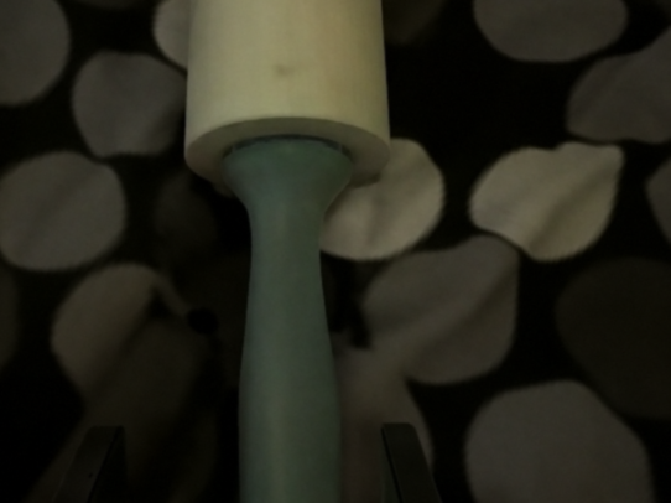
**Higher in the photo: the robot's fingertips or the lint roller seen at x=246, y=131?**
the lint roller seen at x=246, y=131

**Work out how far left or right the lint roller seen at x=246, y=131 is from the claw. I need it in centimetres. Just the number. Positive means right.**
-0.3

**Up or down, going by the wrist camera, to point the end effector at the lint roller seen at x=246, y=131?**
up

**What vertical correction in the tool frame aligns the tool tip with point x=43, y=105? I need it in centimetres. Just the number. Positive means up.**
6.2

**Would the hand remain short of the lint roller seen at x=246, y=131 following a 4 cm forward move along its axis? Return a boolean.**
true

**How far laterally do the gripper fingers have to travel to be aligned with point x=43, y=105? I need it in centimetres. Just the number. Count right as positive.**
-6.6

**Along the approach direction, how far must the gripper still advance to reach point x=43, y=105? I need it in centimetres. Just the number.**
9.1

